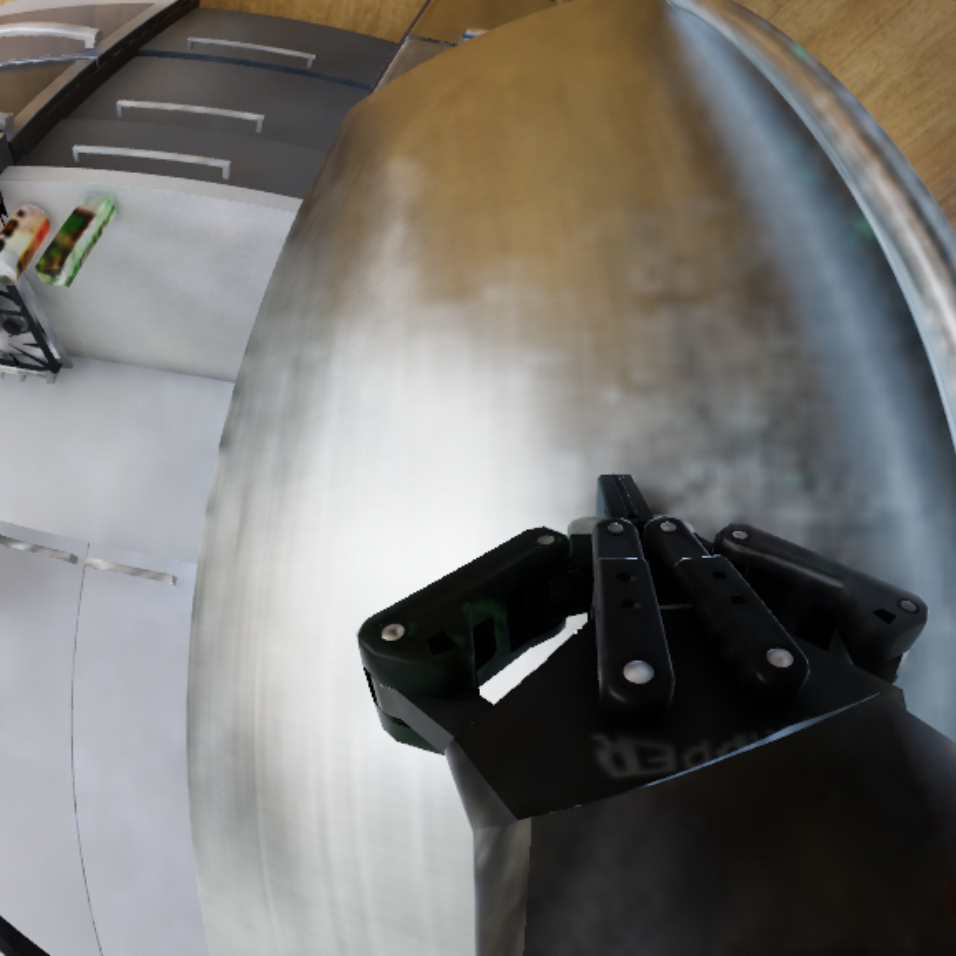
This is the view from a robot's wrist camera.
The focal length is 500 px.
Prompt: What do the fingertips have to move, sideways, up/down and forward/back, to reach pixel (x=372, y=583)? In metres, please. A rough figure will do. Leave out the unit. Positive means left and down and forward.
Response: [+0.10, +0.05, +0.02]

Prompt: How much does the wrist need to advance for the fingertips to be even with pixel (x=540, y=231)? In metres, please. A rough figure will do. Leave out the unit.
Response: 0.12

Prompt: Relative to the gripper, is pixel (x=540, y=231) on the left?
Response: Yes.

Prompt: Current distance from fingertips to pixel (x=613, y=93)? In metres, please. A rough figure will do. Leave out the unit.
Response: 0.29

Prompt: In the end effector frame, what up/down move lines me up with pixel (x=540, y=231)? In metres, please. A rough figure will do. Leave out the unit. Use signs: + is down.
Response: -0.10

